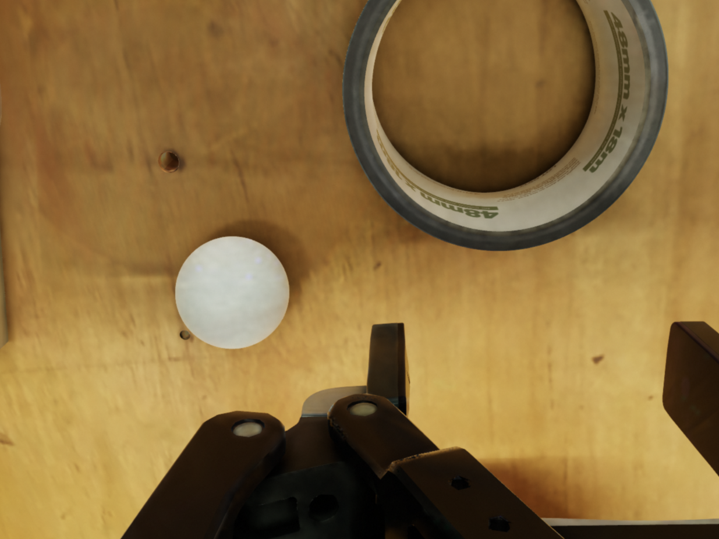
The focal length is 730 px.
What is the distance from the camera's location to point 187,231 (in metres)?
0.273

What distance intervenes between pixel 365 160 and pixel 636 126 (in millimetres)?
77

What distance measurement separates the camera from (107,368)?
29.5cm

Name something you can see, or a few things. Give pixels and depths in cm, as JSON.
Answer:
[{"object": "white ball", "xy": [219, 280], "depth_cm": 23.9}, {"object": "grey tape roll", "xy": [624, 102], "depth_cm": 21.7}]

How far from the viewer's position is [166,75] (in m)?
0.253

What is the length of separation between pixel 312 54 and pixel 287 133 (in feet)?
0.094

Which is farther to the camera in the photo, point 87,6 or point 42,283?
point 42,283

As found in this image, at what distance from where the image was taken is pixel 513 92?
0.819 ft

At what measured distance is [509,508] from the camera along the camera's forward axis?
3.43 inches

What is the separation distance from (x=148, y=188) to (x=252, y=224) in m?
0.040

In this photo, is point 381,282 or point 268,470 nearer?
point 268,470

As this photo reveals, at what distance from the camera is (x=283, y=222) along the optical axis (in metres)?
0.270

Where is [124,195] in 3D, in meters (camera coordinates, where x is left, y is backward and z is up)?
(0.087, -0.269, 0.027)

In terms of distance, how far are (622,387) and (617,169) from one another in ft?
0.369

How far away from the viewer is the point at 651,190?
25.9cm

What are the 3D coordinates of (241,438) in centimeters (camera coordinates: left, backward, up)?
(1.8, -11.1, -2.6)

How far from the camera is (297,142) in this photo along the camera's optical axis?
0.259 metres

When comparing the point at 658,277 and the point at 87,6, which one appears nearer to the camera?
the point at 87,6
